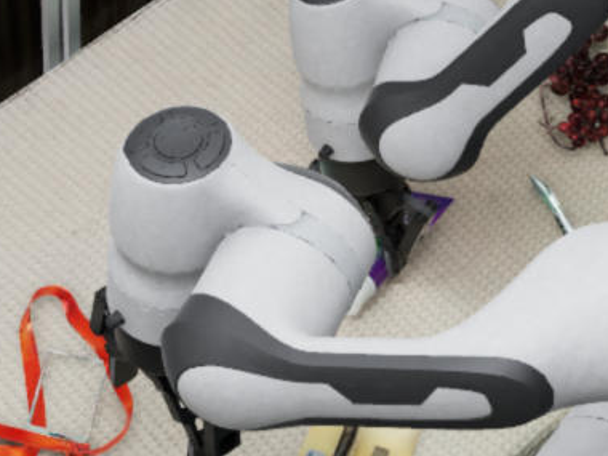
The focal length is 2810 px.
From the camera's point of view, is the point at (528, 85) more than 4 m away?
no
Depth to the orange lanyard at (74, 384), please. Give it in m. Leave out the unit.
2.47
Distance of the point at (383, 408) from camera < 1 m?
no
Do you think the point at (448, 276) or the point at (226, 148) is closer to the camera?
point at (226, 148)
whats closer to the camera the point at (397, 37) or the point at (311, 264)
point at (311, 264)
